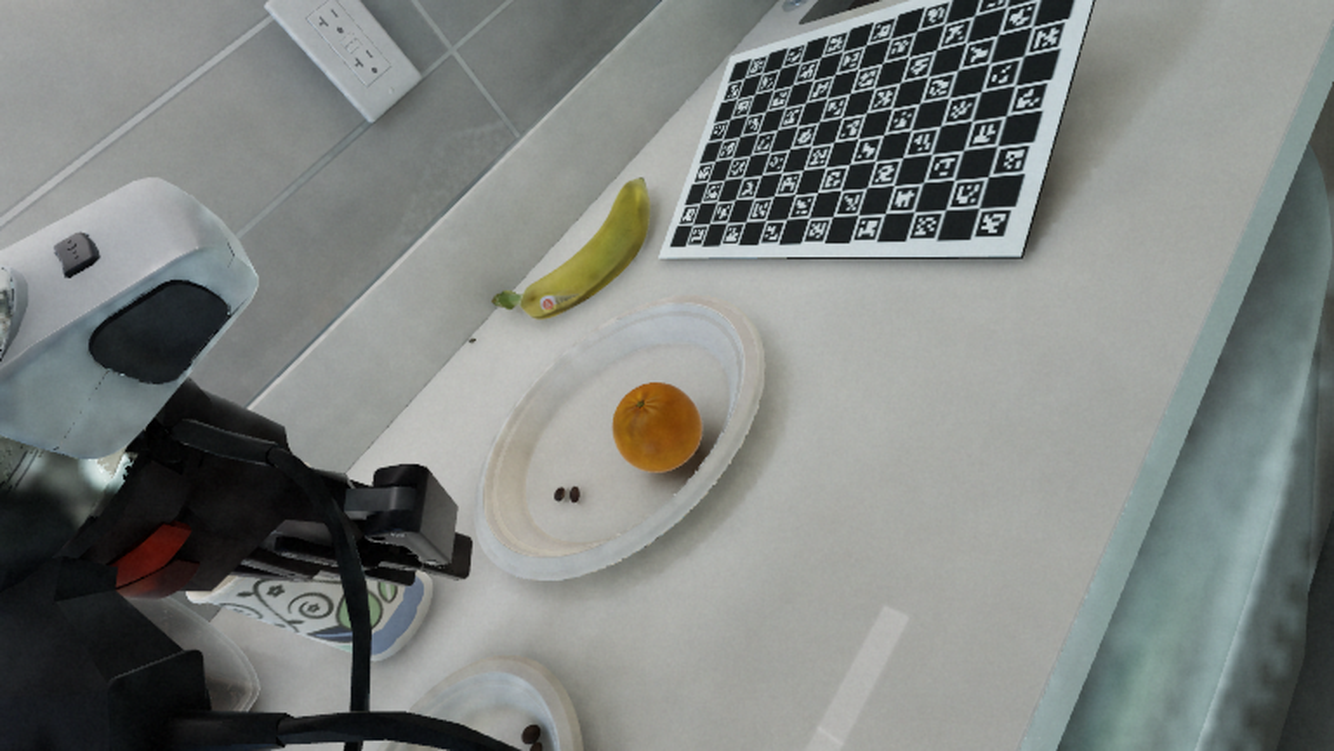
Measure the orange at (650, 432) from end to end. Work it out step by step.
Physical size ~ 5.0 cm
Edge pixels: (625, 458), (687, 396)
Size in pixels = sqrt((687 - 625)**2 + (458 - 396)**2) = 88 px
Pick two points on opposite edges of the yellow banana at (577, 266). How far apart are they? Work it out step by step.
Physical size ~ 15.4 cm
Edge pixels: (524, 312), (649, 206)
Size in pixels = sqrt((649 - 524)**2 + (312 - 206)**2) = 164 px
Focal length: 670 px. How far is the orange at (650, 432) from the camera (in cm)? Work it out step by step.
Distance = focal length * physical size / size in pixels = 670 * 5.0 / 88 = 38.1 cm
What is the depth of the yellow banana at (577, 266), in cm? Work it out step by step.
Distance = focal length * physical size / size in pixels = 670 * 15.4 / 164 = 62.9 cm
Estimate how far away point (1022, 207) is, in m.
0.369
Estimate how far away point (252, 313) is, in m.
0.584
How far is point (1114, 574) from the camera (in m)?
0.259
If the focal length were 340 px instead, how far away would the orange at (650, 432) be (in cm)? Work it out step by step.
Distance = focal length * physical size / size in pixels = 340 * 5.0 / 88 = 19.3 cm
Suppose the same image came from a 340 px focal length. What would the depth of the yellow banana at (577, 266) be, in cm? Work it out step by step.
Distance = focal length * physical size / size in pixels = 340 * 15.4 / 164 = 31.9 cm
